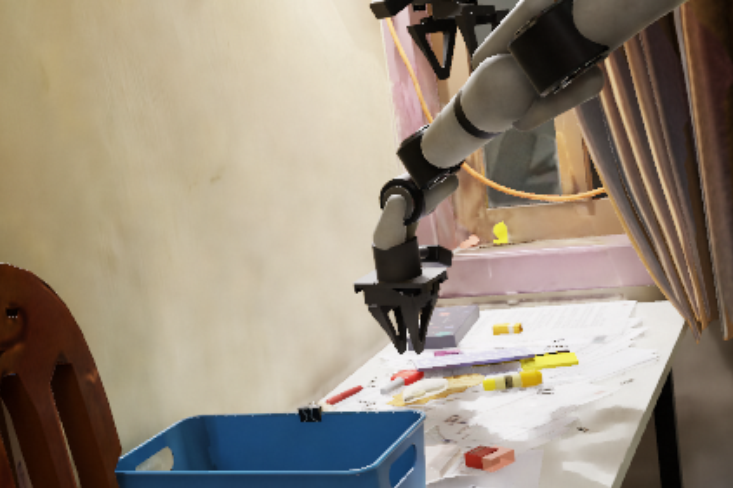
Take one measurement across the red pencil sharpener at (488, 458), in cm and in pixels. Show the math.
Actual span ≈ 5.1 cm
Edges: (465, 458), (515, 458)
Span in the image = 515 - 465 = 50 px
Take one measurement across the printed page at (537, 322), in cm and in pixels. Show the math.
Actual span ≈ 23.3 cm
Edges: (472, 327), (628, 316)
Span in the image = sqrt((628 - 472)^2 + (327 - 316)^2) = 156 px
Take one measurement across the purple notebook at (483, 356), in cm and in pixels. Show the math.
Actual span ≈ 15.9 cm
Edges: (413, 366), (531, 351)
Span in the image = sqrt((531 - 413)^2 + (366 - 351)^2) = 119 px
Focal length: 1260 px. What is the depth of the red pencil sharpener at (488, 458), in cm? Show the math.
Distance = focal length * actual span / span in the image = 1260 * 5.1 / 50 = 128.5 cm
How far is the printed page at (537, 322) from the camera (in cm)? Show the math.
Distance = focal length * actual span / span in the image = 1260 * 23.3 / 156 = 188.2 cm
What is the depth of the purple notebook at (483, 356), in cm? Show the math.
Distance = focal length * actual span / span in the image = 1260 * 15.9 / 119 = 168.4 cm
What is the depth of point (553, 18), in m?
1.18
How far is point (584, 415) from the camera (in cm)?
142.7
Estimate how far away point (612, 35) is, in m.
1.18
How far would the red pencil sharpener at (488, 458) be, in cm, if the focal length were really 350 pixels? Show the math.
Distance = focal length * actual span / span in the image = 350 * 5.1 / 50 = 35.7 cm
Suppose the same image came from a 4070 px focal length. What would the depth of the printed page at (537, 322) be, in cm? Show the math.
Distance = focal length * actual span / span in the image = 4070 * 23.3 / 156 = 607.9 cm
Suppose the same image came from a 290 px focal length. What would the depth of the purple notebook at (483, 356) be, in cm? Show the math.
Distance = focal length * actual span / span in the image = 290 * 15.9 / 119 = 38.7 cm
